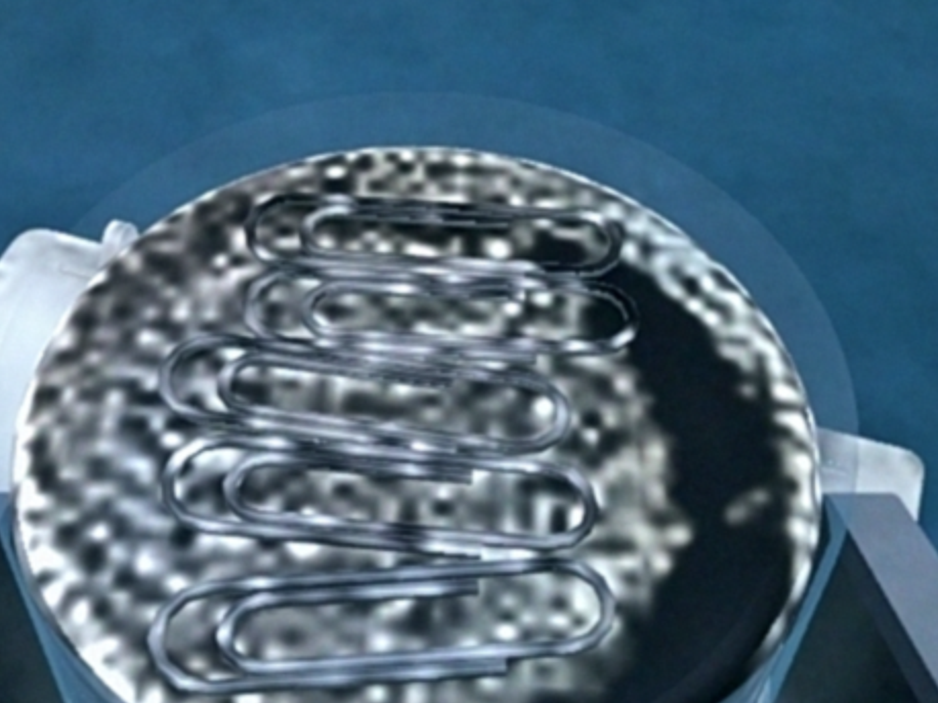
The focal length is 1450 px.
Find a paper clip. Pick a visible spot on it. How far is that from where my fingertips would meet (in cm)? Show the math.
Where the fingertips would meet: pixel (421, 620), depth ≈ 10.9 cm
Paper clip: pixel (314, 675), depth ≈ 8.6 cm
Ahead = object depth - fingertip depth = 8.6 - 10.9 = -2.3 cm
Right of the fingertips ≈ -0.7 cm
Down from the fingertips ≈ -0.1 cm
Total distance = sqrt(ahead^2 + right^2 + down^2) = sqrt((-2.3)^2 + (-0.7)^2 + (-0.1)^2) = 2.4 cm
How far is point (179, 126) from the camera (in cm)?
25.4
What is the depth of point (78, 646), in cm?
8.9
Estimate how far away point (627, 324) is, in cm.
10.4
